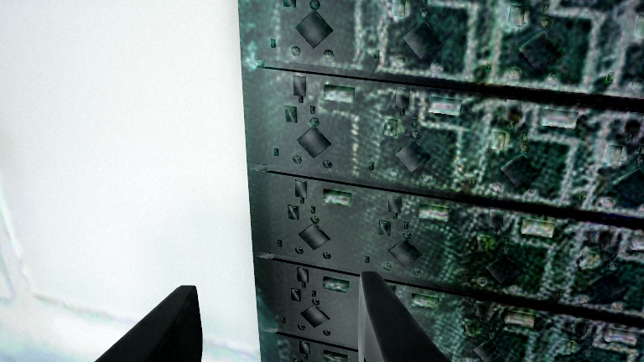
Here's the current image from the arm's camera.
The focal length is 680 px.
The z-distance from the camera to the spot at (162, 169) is 0.167 m.
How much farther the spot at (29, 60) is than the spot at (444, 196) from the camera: 0.027 m.
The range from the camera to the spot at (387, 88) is 0.129 m.
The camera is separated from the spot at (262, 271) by 0.162 m.
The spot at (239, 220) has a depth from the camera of 0.166 m.
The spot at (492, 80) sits 0.123 m from the camera.
